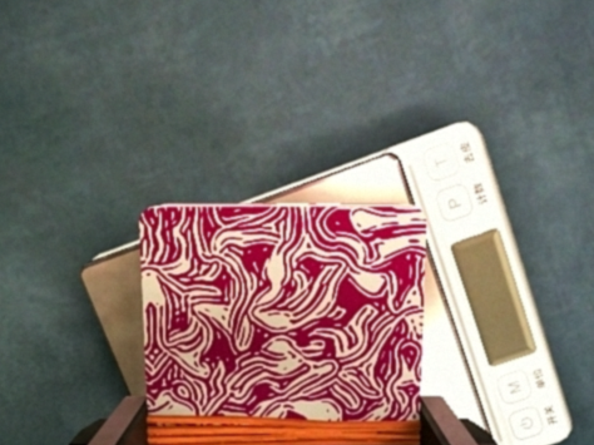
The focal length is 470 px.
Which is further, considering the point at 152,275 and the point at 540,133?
the point at 540,133

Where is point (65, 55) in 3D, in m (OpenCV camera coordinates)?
(-0.074, -0.053, 0.150)

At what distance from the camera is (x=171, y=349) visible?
9.7 cm

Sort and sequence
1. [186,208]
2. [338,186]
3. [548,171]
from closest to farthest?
1. [186,208]
2. [338,186]
3. [548,171]

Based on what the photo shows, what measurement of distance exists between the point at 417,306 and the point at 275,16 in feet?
0.338

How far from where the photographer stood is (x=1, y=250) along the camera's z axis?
0.505ft

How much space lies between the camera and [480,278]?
14.3 centimetres

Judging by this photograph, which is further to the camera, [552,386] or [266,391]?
[552,386]

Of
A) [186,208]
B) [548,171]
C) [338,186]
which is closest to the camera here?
[186,208]

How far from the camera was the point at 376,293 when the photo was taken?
0.318 ft

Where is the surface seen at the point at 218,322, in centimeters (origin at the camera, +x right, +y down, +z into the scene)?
(-1.6, 2.1, 9.7)

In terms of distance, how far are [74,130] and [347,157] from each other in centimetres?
8.9

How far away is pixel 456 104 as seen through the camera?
0.504ft

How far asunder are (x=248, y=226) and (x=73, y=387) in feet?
0.353

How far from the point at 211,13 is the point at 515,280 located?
12.5 centimetres

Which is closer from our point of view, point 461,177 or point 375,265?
point 375,265

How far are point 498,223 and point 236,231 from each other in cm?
8.6

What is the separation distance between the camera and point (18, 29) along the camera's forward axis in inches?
5.86

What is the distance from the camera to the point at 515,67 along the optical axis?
15.3 cm

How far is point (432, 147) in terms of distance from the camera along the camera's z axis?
0.140 metres

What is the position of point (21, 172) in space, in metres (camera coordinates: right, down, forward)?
(-0.090, -0.016, 0.152)

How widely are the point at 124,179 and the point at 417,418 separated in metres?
0.113

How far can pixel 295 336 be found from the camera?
0.098 meters
